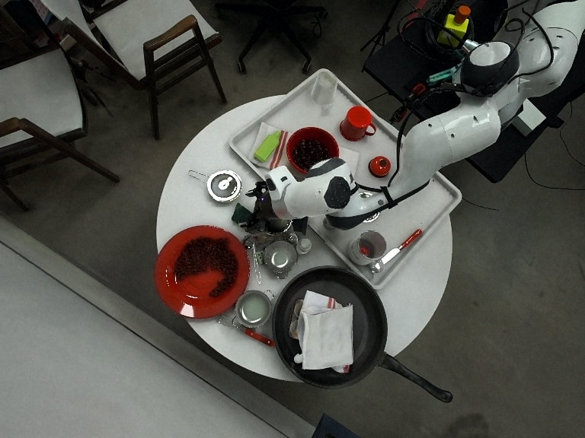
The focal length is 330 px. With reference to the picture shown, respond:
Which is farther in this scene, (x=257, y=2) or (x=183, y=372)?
(x=257, y=2)

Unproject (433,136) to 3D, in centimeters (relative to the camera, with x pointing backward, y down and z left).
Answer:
(-67.6, -17.1, -29.3)

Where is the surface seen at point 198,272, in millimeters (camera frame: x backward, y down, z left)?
(-918, 151, 264)

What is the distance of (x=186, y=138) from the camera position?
182.2 centimetres

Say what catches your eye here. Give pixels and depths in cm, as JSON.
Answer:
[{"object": "office chair", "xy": [277, 16], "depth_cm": 194.0}, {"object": "green bottle", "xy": [263, 153], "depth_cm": 100.4}, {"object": "white towel", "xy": [335, 351], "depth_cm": 83.3}, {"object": "red plate", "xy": [174, 294], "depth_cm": 88.2}, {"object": "armchair", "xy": [148, 42], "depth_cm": 127.5}]

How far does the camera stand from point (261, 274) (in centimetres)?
93.8

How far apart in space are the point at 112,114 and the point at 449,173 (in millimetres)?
1951

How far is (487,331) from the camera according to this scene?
170.1 centimetres

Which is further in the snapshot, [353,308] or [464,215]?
[464,215]

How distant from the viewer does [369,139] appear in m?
1.10

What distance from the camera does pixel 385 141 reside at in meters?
1.10

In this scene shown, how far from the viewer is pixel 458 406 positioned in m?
1.58

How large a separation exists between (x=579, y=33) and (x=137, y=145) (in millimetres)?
1811

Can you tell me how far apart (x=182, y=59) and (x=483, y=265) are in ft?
6.10

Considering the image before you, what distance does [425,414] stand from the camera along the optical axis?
1.55 meters

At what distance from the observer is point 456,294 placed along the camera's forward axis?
1738mm

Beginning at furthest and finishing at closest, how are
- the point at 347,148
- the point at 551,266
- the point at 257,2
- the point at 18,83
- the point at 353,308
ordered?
the point at 257,2
the point at 551,266
the point at 18,83
the point at 347,148
the point at 353,308

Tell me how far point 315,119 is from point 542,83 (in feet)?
2.01
